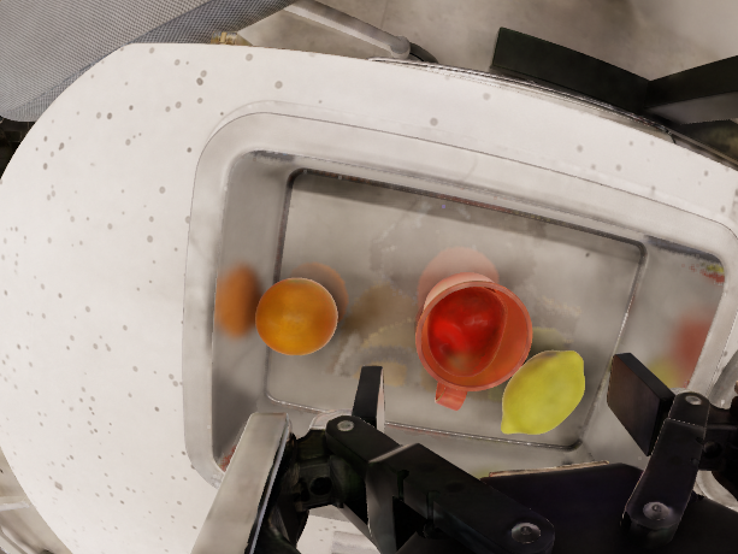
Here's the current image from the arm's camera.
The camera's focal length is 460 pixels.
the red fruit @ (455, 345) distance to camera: 8.1 inches
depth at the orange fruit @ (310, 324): 8.7 inches
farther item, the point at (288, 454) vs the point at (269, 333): the point at (269, 333)
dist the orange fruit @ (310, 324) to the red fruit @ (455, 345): 2.8 inches
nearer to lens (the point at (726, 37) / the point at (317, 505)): the point at (317, 505)
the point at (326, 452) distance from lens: 4.3 inches
